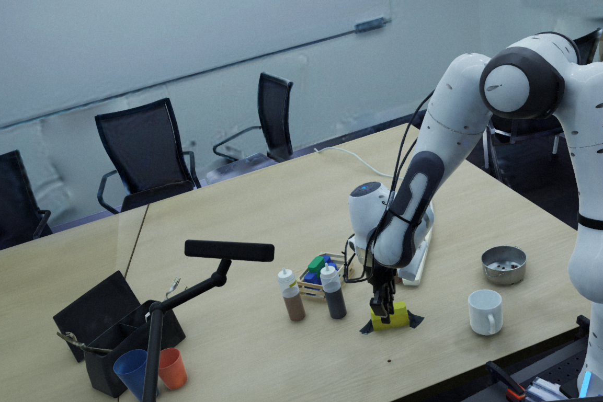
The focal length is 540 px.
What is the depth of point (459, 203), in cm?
188.8
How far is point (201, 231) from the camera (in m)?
2.097
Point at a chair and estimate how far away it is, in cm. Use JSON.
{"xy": [196, 180], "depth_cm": 302.7}
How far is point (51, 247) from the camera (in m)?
2.247
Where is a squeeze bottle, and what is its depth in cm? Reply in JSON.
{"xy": [338, 307], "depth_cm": 147.0}
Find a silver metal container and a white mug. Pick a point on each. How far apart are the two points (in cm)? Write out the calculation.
Silver metal container: pixel (495, 274), depth ≈ 146.1 cm
White mug: pixel (490, 304), depth ≈ 135.3 cm
Offset across the image ≈ 8.3 cm
Depth offset = 146.1 − 135.3 = 10.8 cm
Total distance = √(offset across the image² + depth offset²) = √(8.3² + 10.8²) = 13.6 cm
